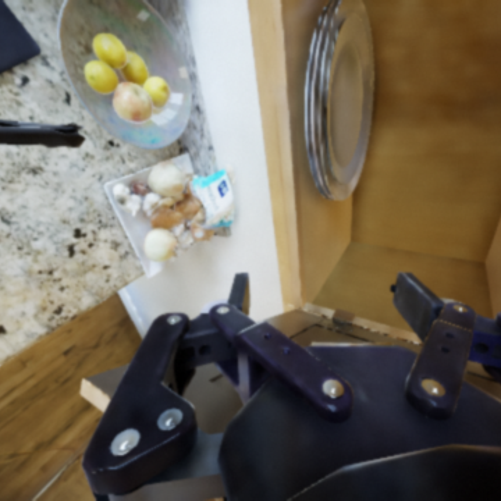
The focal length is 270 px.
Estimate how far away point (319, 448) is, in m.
0.06
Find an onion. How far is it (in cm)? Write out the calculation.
Location: (156, 247)
Edges: (156, 228), (164, 261)
Apparent span = sqrt((164 - 156)**2 + (261 - 228)**2) = 34 px
True span ~ 9.0 cm
Depth = focal length * true span / apparent span = 270 * 9.0 / 34 = 71.5 cm
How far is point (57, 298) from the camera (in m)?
0.59
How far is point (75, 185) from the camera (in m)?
0.59
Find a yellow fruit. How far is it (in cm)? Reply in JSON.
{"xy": [100, 74], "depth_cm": 54.0}
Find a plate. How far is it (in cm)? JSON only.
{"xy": [354, 92], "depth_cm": 41.7}
